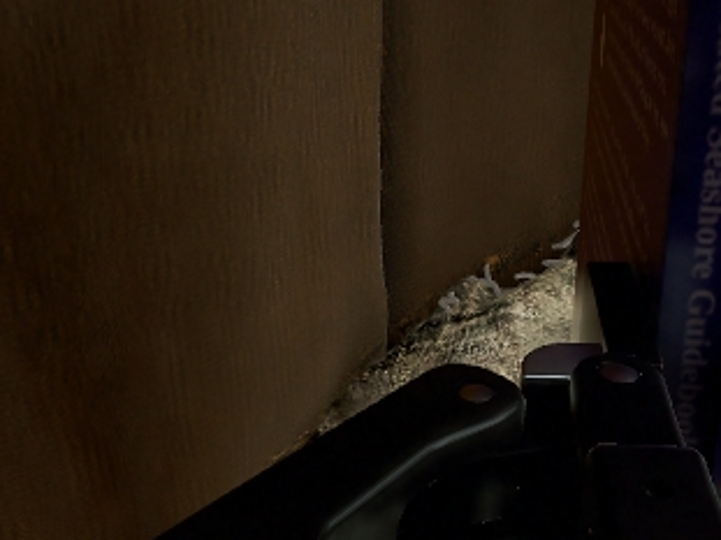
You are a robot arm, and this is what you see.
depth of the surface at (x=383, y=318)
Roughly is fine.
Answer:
43 cm, roughly.
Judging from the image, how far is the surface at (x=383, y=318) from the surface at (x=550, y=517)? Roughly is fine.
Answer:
Estimated: 31 cm.
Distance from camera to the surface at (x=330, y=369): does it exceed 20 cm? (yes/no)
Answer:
Yes
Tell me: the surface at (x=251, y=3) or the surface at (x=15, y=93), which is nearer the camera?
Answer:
The surface at (x=15, y=93) is the nearer one.
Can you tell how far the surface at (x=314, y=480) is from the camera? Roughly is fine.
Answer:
10 cm or so.
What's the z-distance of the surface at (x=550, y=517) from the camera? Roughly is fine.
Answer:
Roughly 12 cm from the viewpoint.
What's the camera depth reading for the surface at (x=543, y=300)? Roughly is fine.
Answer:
It's 42 cm away.
